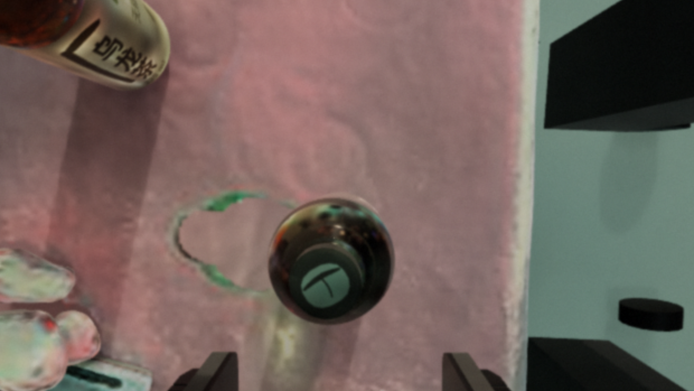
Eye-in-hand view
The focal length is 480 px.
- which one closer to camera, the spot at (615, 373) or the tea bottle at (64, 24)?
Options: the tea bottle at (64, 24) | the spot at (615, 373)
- the tea bottle at (64, 24)
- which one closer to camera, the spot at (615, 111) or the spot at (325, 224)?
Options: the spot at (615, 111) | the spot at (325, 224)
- the spot at (325, 224)
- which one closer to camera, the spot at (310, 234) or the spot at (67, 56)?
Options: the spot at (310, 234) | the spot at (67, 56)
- the spot at (310, 234)
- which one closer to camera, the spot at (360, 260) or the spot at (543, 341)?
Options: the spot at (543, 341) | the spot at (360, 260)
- the spot at (360, 260)
